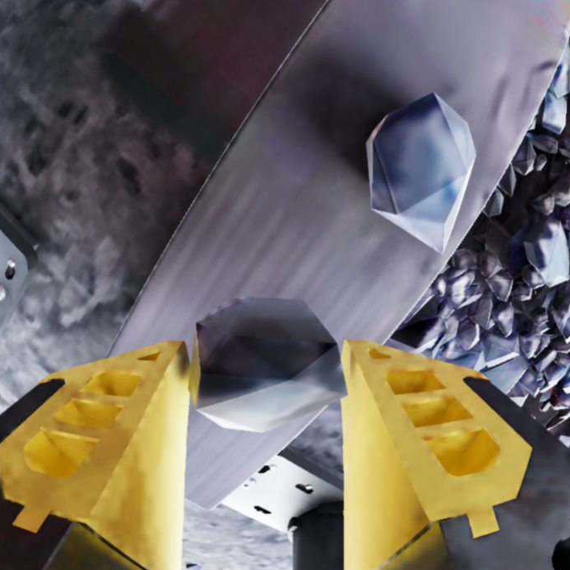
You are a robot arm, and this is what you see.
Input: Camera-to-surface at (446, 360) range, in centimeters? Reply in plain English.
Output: Around 20.3 cm.
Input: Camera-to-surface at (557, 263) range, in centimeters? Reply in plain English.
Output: Around 14.5 cm.
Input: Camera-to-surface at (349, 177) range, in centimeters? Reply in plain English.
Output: Around 10.1 cm.
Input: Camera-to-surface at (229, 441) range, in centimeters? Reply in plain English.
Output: Around 13.7 cm.
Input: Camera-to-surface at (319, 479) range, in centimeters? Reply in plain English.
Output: Around 21.4 cm.
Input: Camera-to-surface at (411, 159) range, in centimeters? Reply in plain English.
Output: Around 7.6 cm.
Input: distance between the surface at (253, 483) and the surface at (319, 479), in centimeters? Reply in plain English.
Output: approx 4.2 cm
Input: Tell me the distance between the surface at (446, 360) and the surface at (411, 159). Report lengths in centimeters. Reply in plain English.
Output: roughly 16.2 cm
